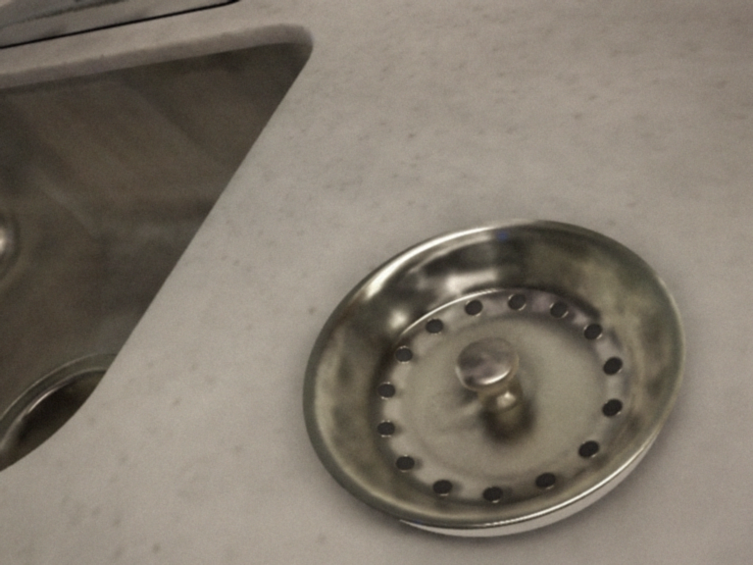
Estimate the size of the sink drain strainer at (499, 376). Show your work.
Actual size ≈ 8.1 cm
Endpoints: (309, 440), (680, 316)
Size in pixels = √((680 - 309)² + (440 - 316)²) = 391 px
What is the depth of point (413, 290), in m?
0.194
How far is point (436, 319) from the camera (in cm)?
19.4
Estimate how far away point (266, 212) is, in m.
0.270
